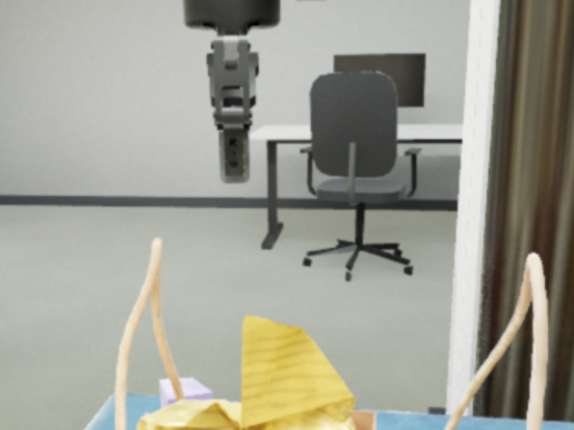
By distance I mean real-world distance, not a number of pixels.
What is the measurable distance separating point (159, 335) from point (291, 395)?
110mm

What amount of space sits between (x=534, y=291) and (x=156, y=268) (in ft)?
0.412

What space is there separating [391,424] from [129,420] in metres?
0.315

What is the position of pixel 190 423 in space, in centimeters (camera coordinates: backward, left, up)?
(-14.3, 2.1, -4.5)

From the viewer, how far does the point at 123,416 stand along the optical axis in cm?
21.9

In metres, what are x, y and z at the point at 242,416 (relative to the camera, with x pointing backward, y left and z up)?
(-0.144, 0.010, -0.043)

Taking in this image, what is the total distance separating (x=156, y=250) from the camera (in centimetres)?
24.0

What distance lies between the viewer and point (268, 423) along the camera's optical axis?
5.82 inches

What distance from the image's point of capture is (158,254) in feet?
0.790

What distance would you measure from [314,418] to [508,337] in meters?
0.104

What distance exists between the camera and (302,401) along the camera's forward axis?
14.9 cm

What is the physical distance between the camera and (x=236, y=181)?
0.504m

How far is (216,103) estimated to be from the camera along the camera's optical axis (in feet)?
1.533

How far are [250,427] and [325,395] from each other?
1.8cm

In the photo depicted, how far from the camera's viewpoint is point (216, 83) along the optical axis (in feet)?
1.529

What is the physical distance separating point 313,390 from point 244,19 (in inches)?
15.26

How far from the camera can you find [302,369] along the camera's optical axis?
15.3cm

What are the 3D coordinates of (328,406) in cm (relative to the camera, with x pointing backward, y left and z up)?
(-15.3, -0.9, -4.3)
